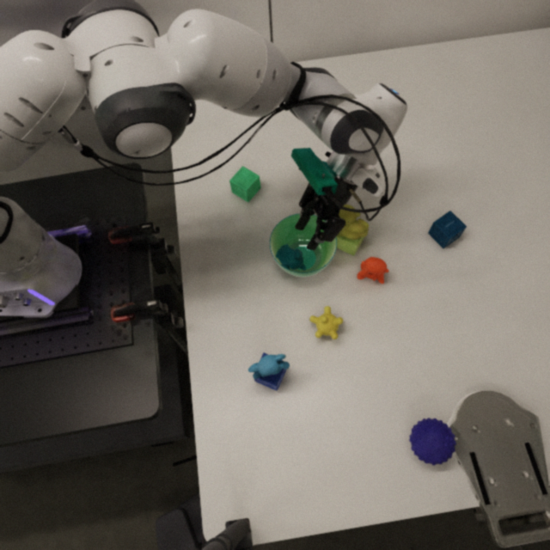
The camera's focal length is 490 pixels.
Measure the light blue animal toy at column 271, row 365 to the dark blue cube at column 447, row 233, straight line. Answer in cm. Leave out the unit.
51.9

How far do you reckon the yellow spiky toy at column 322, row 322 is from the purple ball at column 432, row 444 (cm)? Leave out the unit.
31.7

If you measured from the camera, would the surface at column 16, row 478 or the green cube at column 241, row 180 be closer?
green cube at column 241, row 180

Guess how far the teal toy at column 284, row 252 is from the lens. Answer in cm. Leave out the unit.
111.9

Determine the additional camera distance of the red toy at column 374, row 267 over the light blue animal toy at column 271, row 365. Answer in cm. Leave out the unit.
14.2

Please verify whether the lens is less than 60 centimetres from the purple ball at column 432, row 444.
no

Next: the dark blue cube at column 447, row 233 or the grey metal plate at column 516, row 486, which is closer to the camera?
grey metal plate

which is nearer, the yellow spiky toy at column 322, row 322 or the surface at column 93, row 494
yellow spiky toy at column 322, row 322

